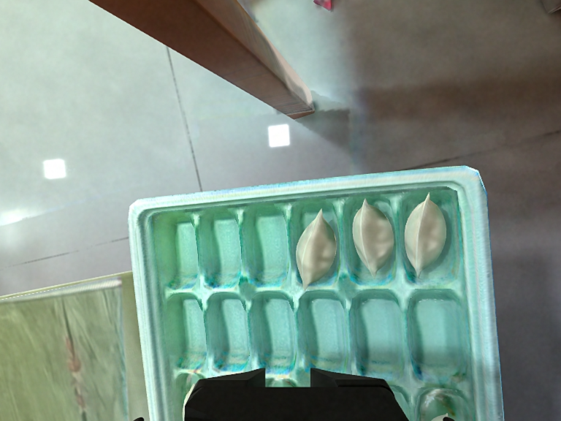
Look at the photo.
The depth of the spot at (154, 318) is 10.0 inches.
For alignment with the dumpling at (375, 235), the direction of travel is right.
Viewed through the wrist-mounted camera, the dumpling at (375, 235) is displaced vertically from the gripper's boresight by 3.2 inches up.
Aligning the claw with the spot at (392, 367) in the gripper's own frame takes 2.8 inches to the right and 0.4 inches down.
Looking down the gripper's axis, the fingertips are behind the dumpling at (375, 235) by 0.7 inches.
